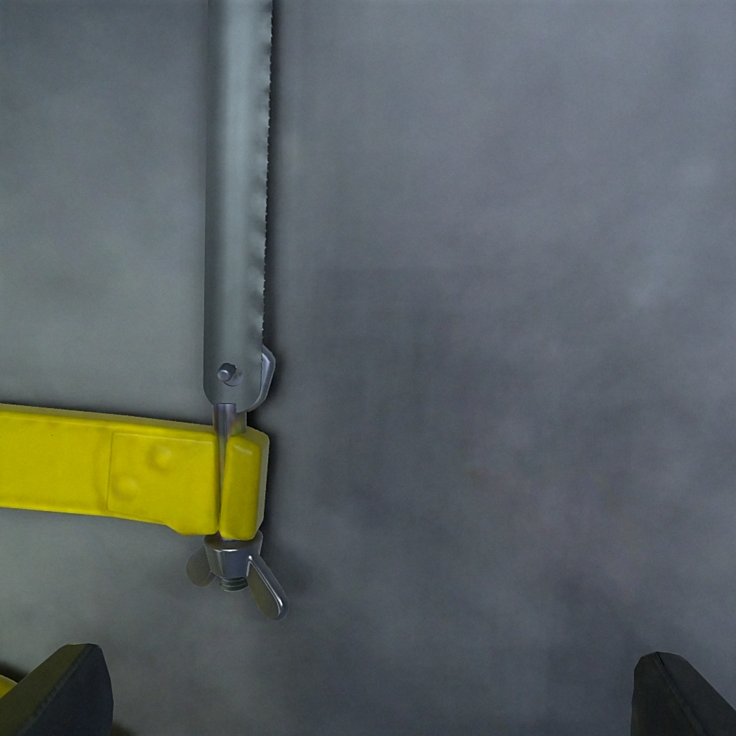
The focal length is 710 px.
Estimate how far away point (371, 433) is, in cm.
14.0
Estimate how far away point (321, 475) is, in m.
0.142
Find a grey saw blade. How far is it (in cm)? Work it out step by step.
Location: (239, 231)
Edge pixels: (205, 205), (266, 206)
Size in the image = √((266 − 205)² + (206 − 205)²) = 61 px
Real size ≈ 1.0 cm
Distance = focal length × real size ÷ size in the image = 710 × 1.0 ÷ 61 = 11.6 cm
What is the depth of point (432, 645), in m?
0.150
